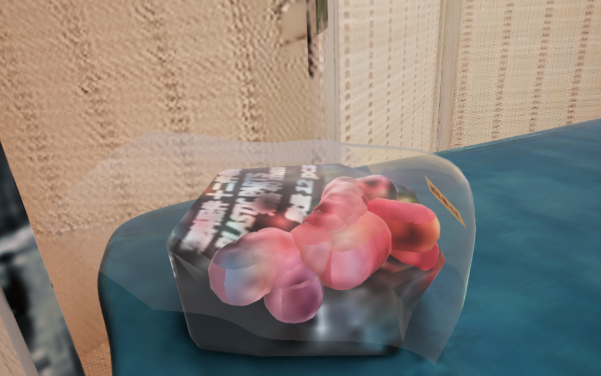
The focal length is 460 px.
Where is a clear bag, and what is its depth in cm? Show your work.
Position in the image: (280, 253)
Endpoints: (52, 234), (471, 258)
Apparent size = sqrt((471 - 52)^2 + (258 - 234)^2) = 420 px
Real size: about 14.0 cm
Distance = focal length * real size / apparent size = 460 * 14.0 / 420 = 15.3 cm
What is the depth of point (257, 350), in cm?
17.2
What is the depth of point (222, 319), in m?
0.171
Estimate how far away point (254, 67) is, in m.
0.405
